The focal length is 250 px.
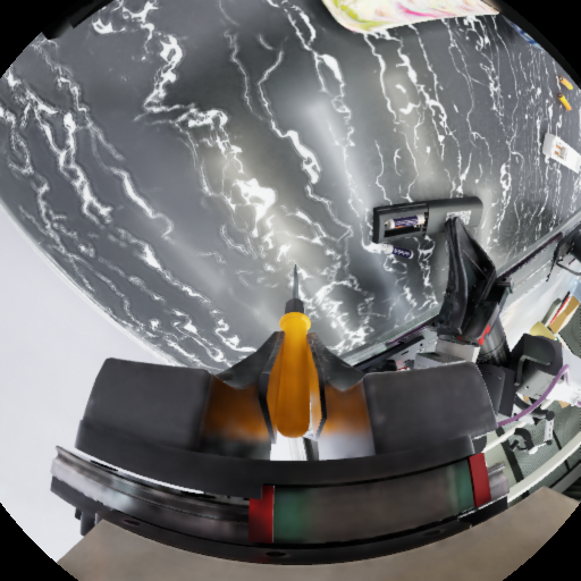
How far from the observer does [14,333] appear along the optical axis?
14.9 cm

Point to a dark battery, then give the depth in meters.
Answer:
(409, 220), 0.223 meters

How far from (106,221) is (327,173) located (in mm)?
214

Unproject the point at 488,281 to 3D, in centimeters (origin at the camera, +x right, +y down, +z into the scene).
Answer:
(22.1, -0.9, 21.5)

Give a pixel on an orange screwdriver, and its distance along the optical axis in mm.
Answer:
[295, 360], 124 mm

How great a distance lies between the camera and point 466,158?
0.197m

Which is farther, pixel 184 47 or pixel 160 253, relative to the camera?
pixel 160 253

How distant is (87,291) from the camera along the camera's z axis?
23.0cm

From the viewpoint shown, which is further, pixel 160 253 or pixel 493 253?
pixel 493 253

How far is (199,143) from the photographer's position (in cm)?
16.4

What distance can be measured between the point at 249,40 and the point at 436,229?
25.9 centimetres

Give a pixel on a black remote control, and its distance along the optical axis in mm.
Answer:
(440,212), 225 mm

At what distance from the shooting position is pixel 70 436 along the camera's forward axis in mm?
166

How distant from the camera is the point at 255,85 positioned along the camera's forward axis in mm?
141

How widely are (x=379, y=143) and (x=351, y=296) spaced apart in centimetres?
18.5

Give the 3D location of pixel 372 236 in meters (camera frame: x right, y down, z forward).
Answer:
(0.087, -0.057, 0.249)

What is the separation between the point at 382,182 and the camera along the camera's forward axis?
0.692 ft

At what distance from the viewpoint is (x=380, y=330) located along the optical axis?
0.370 metres

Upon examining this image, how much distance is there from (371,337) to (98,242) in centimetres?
39.4

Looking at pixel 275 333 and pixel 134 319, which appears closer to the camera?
pixel 275 333
